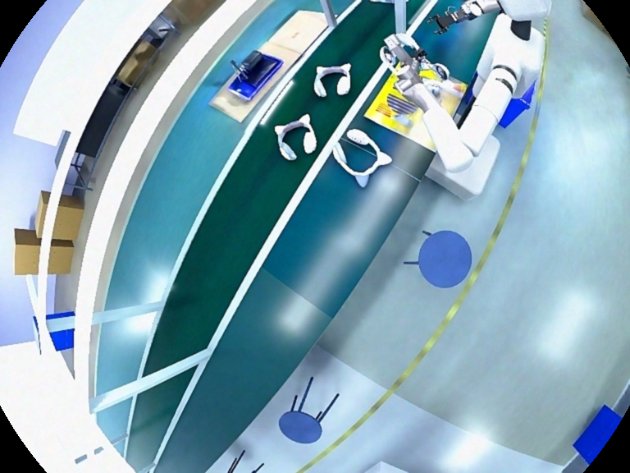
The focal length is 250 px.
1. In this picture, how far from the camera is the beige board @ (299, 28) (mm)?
1138
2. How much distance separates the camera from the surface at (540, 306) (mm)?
1302
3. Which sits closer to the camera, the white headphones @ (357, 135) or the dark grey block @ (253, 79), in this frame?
white headphones
